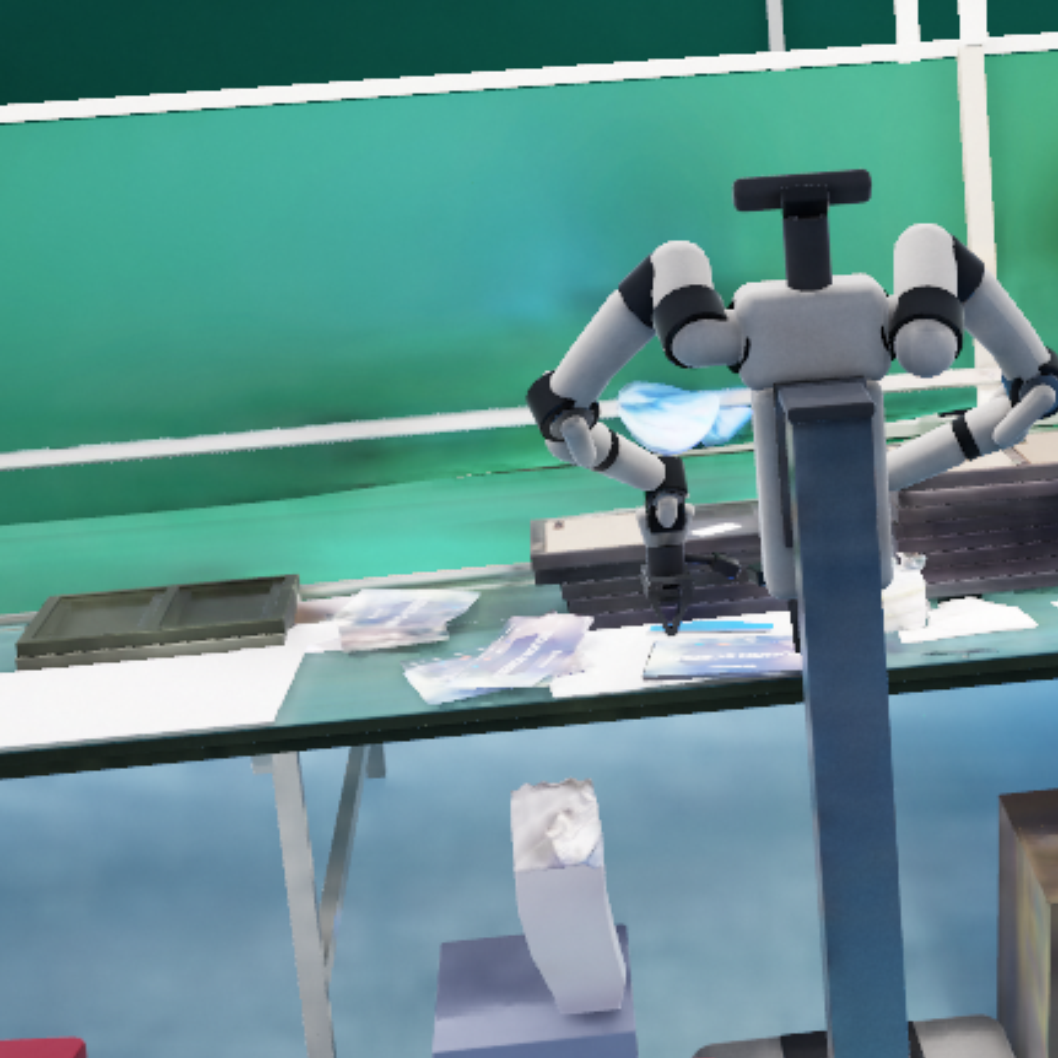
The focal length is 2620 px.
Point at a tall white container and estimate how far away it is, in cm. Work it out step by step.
Location: (587, 970)
Edge pixels: (544, 781), (584, 1011)
Size in pixels = √((584 - 544)² + (1011 - 781)²) = 233 px
True size ≈ 33.0 cm
Depth = focal length · true size / size in pixels = 2620 · 33.0 / 233 = 371.1 cm
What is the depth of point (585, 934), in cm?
365.5
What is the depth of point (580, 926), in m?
3.65
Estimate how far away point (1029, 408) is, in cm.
360.2
